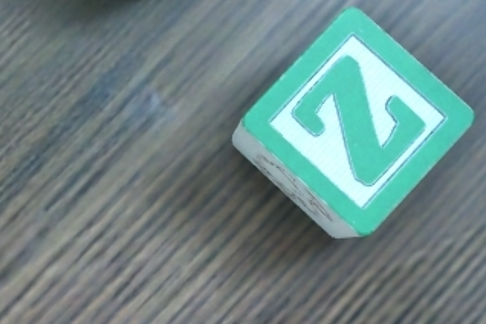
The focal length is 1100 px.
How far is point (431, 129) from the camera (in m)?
0.19
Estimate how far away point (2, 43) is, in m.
0.23
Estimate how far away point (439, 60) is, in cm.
22.4
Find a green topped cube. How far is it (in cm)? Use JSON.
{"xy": [350, 139], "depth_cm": 19.2}
